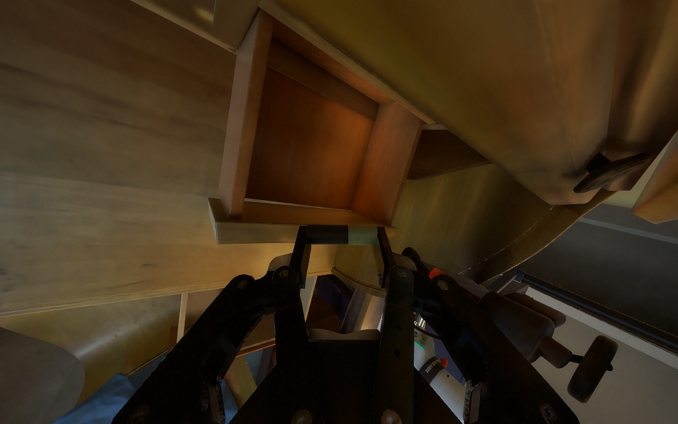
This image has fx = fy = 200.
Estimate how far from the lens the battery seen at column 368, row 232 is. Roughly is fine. 0.13 metres
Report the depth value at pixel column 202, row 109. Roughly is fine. 0.30 metres
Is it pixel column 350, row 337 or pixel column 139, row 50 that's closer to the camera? pixel column 350, row 337
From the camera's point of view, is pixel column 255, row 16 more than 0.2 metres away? no
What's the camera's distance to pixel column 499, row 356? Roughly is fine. 0.07 metres
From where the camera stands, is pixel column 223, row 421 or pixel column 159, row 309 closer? pixel column 223, row 421
